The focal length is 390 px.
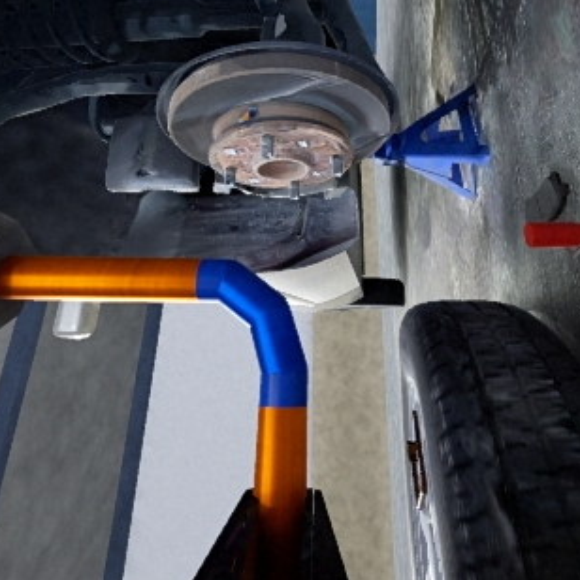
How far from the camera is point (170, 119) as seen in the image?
0.353 m

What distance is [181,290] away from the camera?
0.247ft

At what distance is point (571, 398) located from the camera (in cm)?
38.4

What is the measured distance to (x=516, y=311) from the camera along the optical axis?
1.651 ft

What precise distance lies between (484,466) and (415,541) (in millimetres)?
512

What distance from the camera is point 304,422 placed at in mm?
72

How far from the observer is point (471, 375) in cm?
41.4

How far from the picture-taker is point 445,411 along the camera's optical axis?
1.333 ft

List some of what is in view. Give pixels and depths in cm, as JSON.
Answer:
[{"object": "blue jack stand", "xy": [422, 149], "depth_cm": 73.8}]

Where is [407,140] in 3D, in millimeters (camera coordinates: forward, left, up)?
(761, -260, 333)

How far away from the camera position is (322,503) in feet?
0.226

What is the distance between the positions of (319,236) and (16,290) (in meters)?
0.702

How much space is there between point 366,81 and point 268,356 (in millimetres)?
314

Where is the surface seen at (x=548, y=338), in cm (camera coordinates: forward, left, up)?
(44.5, -29.0, -3.9)

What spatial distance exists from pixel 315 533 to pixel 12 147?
77.9 centimetres
